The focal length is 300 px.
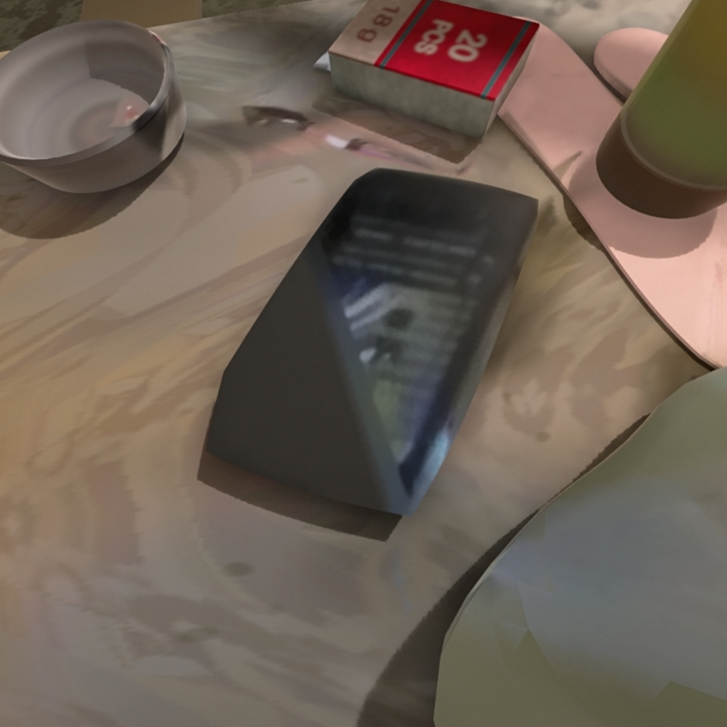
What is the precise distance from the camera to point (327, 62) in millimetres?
172

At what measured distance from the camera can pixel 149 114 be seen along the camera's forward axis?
131 mm

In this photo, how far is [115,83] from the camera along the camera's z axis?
0.165m

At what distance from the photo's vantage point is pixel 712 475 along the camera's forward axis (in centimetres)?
7.6

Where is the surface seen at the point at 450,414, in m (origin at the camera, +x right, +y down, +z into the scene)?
(0.029, 0.018, 0.105)

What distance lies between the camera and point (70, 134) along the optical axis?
15.6cm

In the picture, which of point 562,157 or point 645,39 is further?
point 645,39

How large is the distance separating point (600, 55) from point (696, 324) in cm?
15.6

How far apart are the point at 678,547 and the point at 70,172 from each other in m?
0.246

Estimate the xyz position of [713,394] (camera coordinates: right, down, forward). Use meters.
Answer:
(0.110, 0.010, 0.099)

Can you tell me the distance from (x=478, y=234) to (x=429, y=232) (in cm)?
2.0

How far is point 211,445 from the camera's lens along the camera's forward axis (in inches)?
4.09

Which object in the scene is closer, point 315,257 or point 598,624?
point 598,624

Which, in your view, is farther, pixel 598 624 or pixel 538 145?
pixel 538 145

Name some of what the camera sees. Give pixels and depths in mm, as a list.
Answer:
- small red box (393, 62): 144 mm
- small round bowl (98, 98): 164 mm
- black rectangular slab (363, 425): 104 mm

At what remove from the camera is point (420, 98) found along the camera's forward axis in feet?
0.488

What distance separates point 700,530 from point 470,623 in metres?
0.055

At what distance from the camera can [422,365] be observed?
0.109 m
